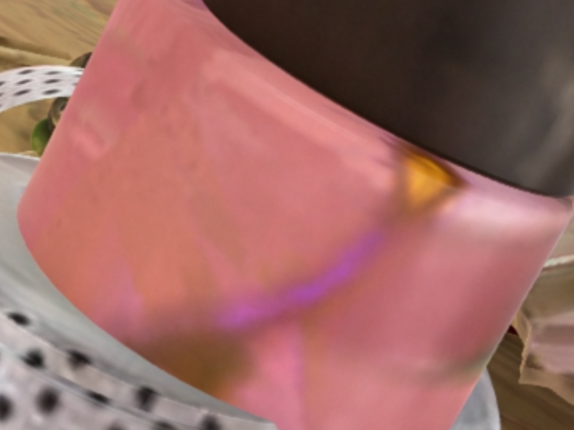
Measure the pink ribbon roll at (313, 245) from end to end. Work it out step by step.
Physical size: about 6.5 cm
Opposite edges: (66, 103), (495, 350)
Size in pixels = sqrt((495 - 66)^2 + (350 - 103)^2) = 495 px
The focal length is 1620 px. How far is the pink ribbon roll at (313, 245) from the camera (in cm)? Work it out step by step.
Distance = focal length * physical size / size in pixels = 1620 * 6.5 / 495 = 21.3 cm
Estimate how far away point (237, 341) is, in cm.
19.8
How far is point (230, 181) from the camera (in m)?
0.196
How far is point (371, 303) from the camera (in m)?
0.199
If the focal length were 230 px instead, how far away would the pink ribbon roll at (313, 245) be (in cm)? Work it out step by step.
Distance = focal length * physical size / size in pixels = 230 * 6.5 / 495 = 3.0 cm
